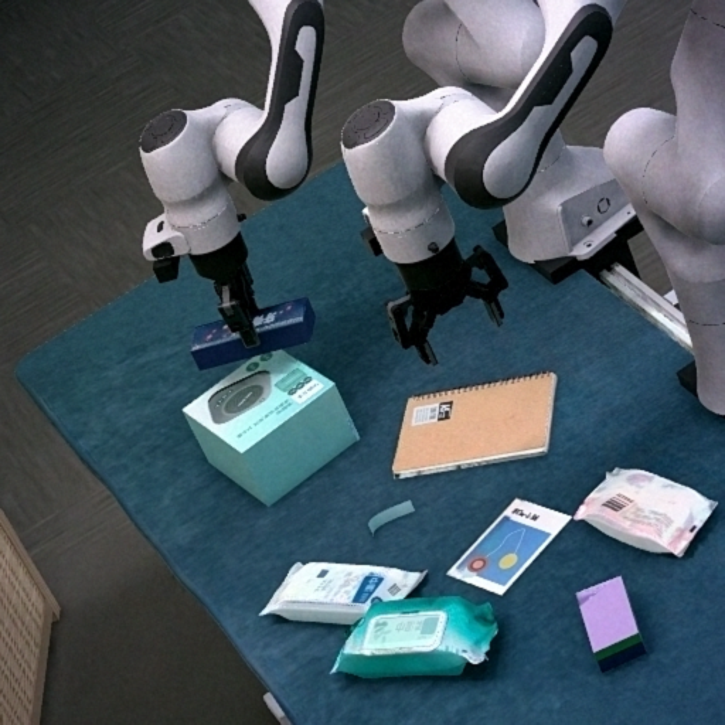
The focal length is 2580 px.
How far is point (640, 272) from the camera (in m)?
4.839
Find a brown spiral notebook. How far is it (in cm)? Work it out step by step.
Position in the image: (501, 412)
Edge pixels: (399, 437), (553, 411)
Apparent size = √((553 − 399)² + (437 − 411)²) = 156 px
Real size ≈ 21.6 cm
Depth = focal length × real size ÷ apparent size = 2580 × 21.6 ÷ 156 = 357.2 cm
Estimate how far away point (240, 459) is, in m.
3.434
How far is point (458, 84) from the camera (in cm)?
351.5
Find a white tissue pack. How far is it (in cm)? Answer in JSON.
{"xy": [652, 517], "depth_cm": 313.1}
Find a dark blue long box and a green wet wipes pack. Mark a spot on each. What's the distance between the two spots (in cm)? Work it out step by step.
Dark blue long box: pixel (293, 332), depth ≈ 345.7 cm
Green wet wipes pack: pixel (424, 628), depth ≈ 309.1 cm
Offset across the image ≈ 39.6 cm
Depth offset = 345.7 − 309.1 = 36.6 cm
Straight-line distance = √(offset across the image² + depth offset²) = √(39.6² + 36.6²) = 53.9 cm
